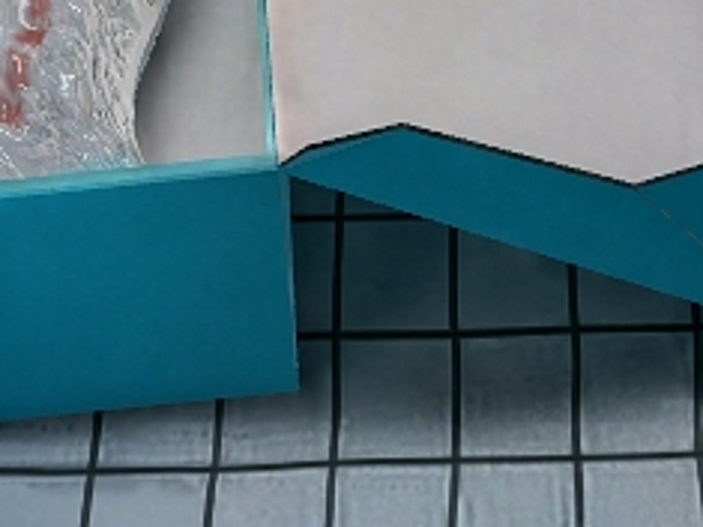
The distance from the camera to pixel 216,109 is 680mm.
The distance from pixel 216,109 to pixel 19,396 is 132mm.
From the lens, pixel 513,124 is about 594mm away.
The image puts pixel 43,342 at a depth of 586mm.
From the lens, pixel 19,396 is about 605mm away.
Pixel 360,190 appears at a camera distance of 540mm.
